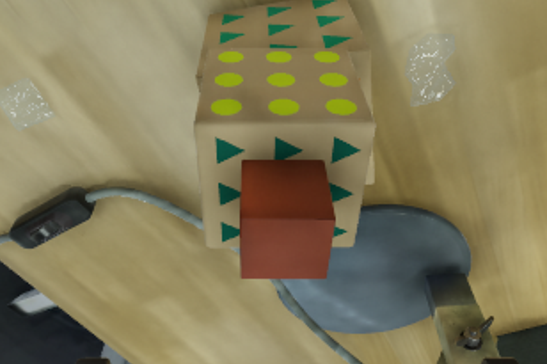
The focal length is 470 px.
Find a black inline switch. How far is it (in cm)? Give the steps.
Pixel: (54, 210)
Edges: (43, 202), (60, 234)
Size in pixels = sqrt((60 - 43)^2 + (234 - 202)^2) = 36 px
Physical size ≈ 2.4 cm
Depth = focal length * physical size / size in pixels = 470 * 2.4 / 36 = 31.3 cm
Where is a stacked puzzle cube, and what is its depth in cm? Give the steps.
Pixel: (315, 84)
Edges: (195, 148), (371, 148)
Size in pixels = 371 - 195 = 176 px
Physical size ≈ 5.3 cm
Depth = focal length * physical size / size in pixels = 470 * 5.3 / 176 = 14.2 cm
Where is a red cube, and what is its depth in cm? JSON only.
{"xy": [301, 221], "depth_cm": 12.2}
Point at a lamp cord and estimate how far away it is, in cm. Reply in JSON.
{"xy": [277, 284], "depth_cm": 33.2}
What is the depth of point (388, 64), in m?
0.259
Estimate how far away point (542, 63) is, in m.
0.259
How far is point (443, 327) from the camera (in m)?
0.315
